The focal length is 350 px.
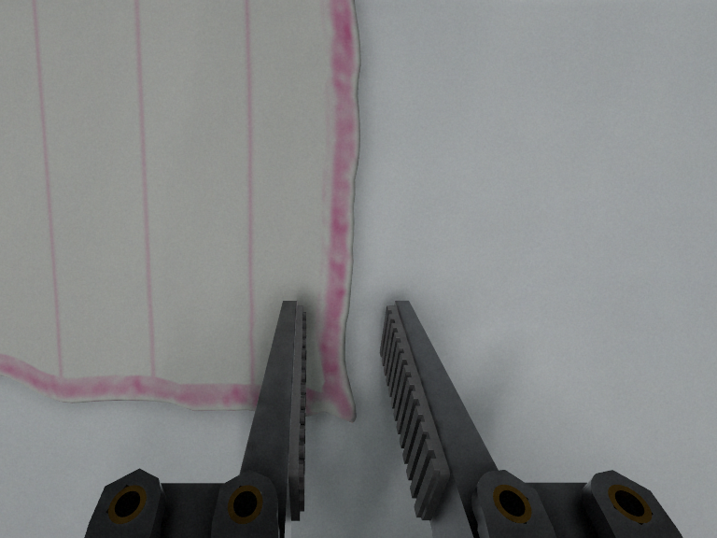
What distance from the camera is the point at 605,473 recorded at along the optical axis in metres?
0.071

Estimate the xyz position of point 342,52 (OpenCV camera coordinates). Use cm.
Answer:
(-0.7, -7.7, 12.2)

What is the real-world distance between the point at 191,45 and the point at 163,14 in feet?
0.054

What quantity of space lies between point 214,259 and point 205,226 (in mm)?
13

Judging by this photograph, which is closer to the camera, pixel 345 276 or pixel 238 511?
pixel 238 511

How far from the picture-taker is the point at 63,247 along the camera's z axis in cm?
13.2

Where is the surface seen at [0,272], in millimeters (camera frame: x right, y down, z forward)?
(-161, 1, 134)

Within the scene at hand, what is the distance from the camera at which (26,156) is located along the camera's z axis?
0.421ft

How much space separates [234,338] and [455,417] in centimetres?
8.8

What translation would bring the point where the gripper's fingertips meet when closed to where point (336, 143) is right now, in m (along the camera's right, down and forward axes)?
(-0.003, -0.067, 0.007)

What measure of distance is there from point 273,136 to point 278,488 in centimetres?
11.1

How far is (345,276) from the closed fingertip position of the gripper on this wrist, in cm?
2.2

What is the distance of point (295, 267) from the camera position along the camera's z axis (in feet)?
0.427

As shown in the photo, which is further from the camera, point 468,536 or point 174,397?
point 174,397

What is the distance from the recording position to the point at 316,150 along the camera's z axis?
4.95 inches

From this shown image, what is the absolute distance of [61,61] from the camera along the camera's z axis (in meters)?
0.124

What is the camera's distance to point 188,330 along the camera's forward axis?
0.134 m

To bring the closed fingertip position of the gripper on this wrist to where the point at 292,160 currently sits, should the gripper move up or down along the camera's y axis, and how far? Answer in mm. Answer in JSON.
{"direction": "up", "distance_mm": 62}

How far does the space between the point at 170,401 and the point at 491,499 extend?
12.8 centimetres

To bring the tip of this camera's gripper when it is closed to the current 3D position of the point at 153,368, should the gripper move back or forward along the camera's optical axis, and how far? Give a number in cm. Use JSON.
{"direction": "forward", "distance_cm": 1.8}

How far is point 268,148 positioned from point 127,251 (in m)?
0.073

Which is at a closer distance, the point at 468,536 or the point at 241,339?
the point at 468,536

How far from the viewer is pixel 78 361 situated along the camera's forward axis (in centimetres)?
13.7

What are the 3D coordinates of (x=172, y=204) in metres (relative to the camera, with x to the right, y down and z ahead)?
(-0.075, -0.026, 0.129)

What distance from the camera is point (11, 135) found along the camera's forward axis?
0.128 m
